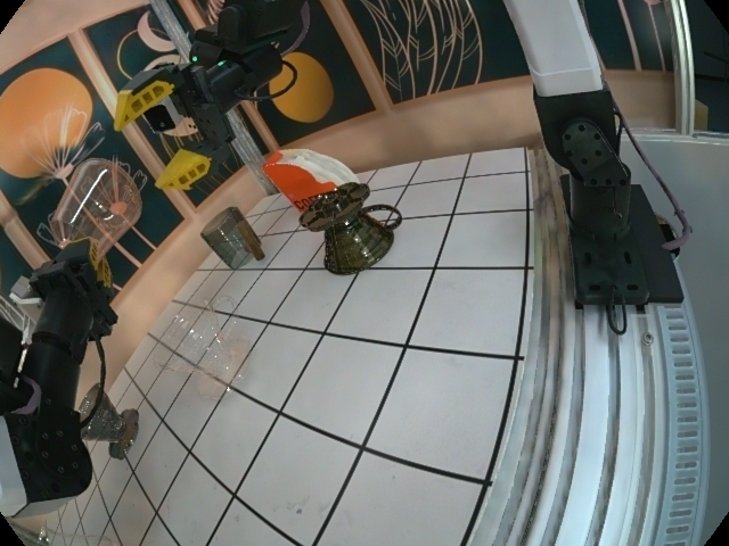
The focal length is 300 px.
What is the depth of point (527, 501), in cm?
14.3
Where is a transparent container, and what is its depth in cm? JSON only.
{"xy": [107, 197], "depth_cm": 21.5}
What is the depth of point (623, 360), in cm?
16.1
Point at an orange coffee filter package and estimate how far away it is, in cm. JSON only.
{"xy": [286, 182], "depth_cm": 53.5}
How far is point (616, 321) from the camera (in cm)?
18.4
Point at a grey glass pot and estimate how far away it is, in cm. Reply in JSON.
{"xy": [236, 254], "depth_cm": 52.3}
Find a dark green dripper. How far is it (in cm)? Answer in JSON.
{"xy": [352, 247], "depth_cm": 36.8}
